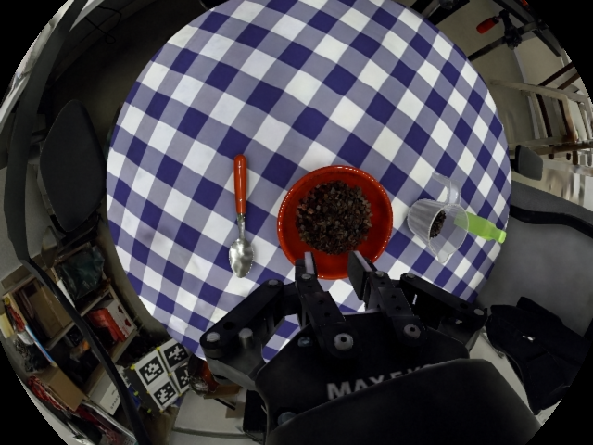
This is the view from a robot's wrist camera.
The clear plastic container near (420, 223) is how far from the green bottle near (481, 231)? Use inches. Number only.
5.0
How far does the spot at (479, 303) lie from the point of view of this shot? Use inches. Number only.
19.8
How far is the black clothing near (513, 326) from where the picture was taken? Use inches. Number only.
8.9
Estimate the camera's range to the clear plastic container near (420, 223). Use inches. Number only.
11.7
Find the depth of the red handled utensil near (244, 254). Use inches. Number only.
13.9
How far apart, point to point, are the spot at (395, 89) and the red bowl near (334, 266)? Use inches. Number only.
12.1
